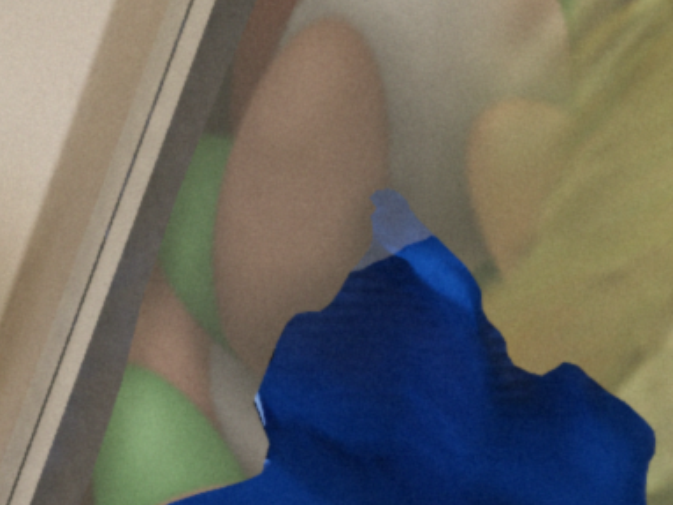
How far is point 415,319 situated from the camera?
0.198m

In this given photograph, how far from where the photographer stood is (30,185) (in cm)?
18.9

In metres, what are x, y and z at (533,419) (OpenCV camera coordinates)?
(0.037, 0.032, 0.181)

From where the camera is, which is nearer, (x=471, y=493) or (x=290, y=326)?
(x=471, y=493)

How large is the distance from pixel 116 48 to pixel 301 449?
8.5 cm

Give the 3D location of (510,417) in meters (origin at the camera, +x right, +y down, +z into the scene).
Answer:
(0.033, 0.031, 0.181)

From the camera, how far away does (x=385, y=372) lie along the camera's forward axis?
0.634 ft

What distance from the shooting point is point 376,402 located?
19.0 centimetres

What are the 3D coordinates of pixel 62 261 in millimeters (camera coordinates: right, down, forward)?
(-57, 2, 211)

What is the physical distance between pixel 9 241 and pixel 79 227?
25mm

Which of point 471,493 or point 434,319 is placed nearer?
point 471,493

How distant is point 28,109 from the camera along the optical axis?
7.41 inches

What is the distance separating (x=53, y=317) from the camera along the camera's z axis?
22.0cm

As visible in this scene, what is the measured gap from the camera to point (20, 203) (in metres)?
0.189

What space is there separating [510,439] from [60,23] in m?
0.113

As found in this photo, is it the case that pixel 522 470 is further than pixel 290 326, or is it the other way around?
pixel 290 326

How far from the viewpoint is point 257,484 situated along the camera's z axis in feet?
0.592

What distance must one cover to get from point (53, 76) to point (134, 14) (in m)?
0.021

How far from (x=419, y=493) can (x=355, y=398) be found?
24 mm

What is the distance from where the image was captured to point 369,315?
201 millimetres
